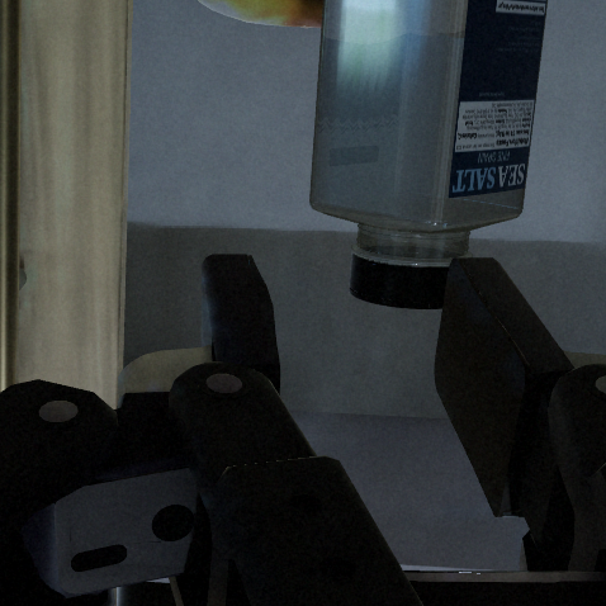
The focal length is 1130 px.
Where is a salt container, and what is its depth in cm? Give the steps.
Pixel: (431, 29)
Endpoints: (318, 79), (536, 94)
Apparent size = √((536 - 318)² + (94 - 79)²) = 219 px
Physical size ≈ 9.6 cm
Distance = focal length × physical size / apparent size = 1130 × 9.6 / 219 = 49.5 cm
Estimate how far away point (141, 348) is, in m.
0.762
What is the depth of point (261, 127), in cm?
71.8
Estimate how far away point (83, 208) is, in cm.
44.6
